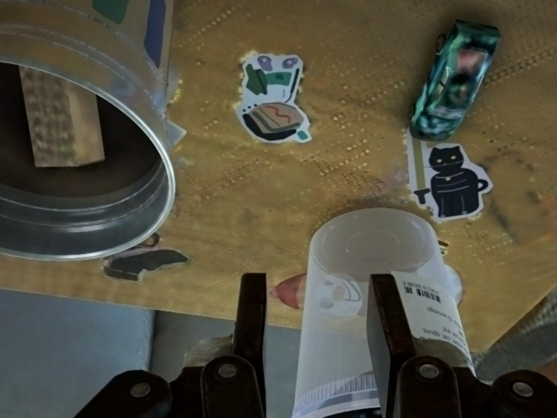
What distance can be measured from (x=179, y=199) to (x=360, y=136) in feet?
0.406

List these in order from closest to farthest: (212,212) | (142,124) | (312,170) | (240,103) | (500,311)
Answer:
(142,124) → (240,103) → (312,170) → (212,212) → (500,311)

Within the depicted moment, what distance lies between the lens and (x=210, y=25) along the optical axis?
0.301 metres

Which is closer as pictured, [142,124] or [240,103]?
[142,124]

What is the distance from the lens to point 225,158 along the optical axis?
1.218 ft

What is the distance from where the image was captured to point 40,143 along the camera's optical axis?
24.4 centimetres

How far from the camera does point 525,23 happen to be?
300mm

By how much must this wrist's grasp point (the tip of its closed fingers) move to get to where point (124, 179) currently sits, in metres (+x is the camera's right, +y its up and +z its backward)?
(-0.073, 0.038, -0.068)

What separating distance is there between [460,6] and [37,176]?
0.673ft

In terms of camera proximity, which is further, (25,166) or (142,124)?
(25,166)

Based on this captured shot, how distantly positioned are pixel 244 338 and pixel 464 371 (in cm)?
5.2

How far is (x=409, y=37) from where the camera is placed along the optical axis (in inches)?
12.07

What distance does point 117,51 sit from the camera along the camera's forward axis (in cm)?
20.0

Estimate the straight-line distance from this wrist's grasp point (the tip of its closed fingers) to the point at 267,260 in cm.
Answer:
27.0

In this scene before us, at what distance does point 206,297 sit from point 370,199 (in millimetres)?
165

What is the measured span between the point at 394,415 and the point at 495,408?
28mm

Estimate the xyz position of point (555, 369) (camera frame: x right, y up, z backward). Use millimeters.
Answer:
(573, -333, -1291)

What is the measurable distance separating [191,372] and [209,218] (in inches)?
10.74

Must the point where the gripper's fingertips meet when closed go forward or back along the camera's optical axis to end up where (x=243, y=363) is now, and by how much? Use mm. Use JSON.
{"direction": "back", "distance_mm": 45}

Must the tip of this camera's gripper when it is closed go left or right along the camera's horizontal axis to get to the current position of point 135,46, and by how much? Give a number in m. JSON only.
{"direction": "left", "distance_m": 0.060}

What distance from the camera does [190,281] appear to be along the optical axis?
47.2 cm

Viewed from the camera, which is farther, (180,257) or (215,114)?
(180,257)

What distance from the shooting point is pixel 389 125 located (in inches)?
13.80

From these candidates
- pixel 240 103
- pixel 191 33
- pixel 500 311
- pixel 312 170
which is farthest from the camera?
pixel 500 311

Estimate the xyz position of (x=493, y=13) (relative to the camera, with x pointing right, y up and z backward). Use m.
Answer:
(0.102, 0.093, -0.296)

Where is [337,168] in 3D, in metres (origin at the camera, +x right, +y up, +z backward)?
(0.036, 0.024, -0.378)

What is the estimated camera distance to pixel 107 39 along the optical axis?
7.86 inches
